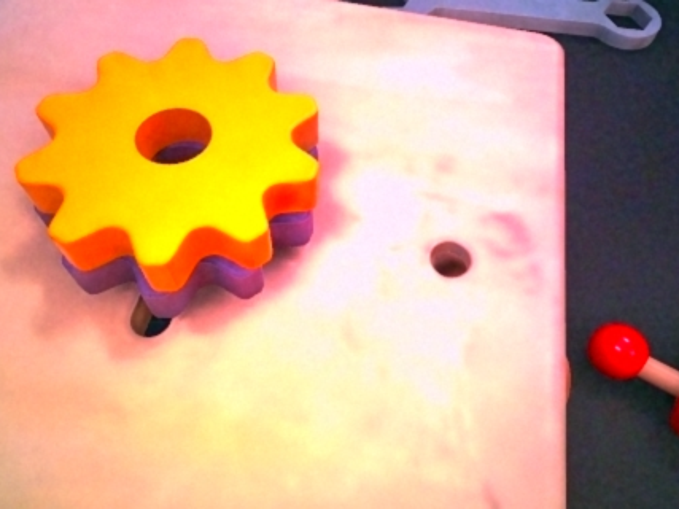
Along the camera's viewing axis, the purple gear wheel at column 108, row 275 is 10.3 centimeters out.
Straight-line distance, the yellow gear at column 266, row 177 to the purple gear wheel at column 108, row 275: 3.4 centimeters.
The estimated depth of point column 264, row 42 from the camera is 14.4 centimeters.
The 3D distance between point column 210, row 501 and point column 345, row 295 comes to 4.2 centimeters.
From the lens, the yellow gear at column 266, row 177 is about 9.7 centimeters away.
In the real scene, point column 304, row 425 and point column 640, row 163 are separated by 24.5 centimeters, point to point.
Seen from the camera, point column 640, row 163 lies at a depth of 27.2 centimeters.
